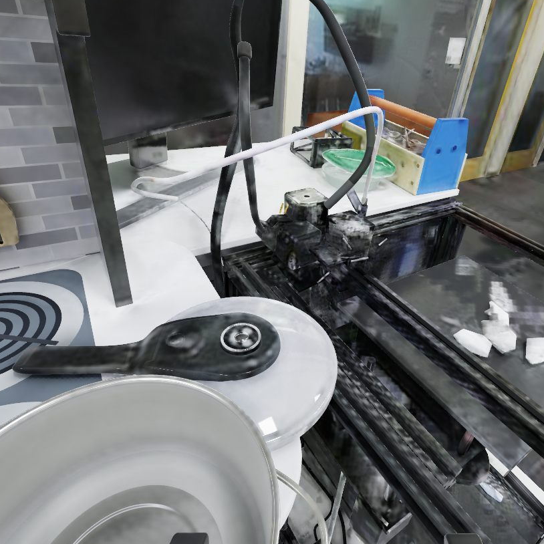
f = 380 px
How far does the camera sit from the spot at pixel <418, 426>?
27.3 centimetres
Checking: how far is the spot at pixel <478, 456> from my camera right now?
34.7 centimetres
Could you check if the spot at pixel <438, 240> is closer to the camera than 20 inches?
no
